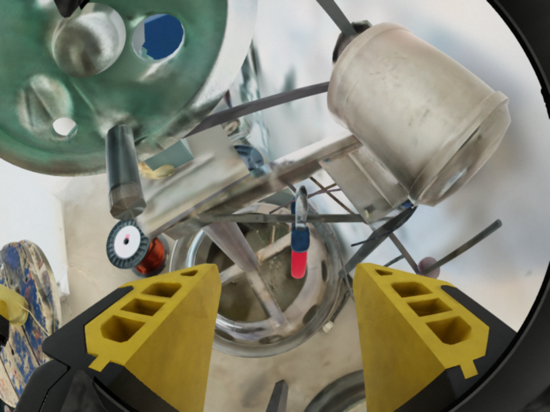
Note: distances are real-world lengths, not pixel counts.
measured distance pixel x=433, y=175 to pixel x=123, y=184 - 20.8 centimeters
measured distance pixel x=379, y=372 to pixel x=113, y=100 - 22.6 centimeters
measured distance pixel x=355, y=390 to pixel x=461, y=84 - 103.7 centimeters
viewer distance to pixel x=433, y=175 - 15.7 centimeters
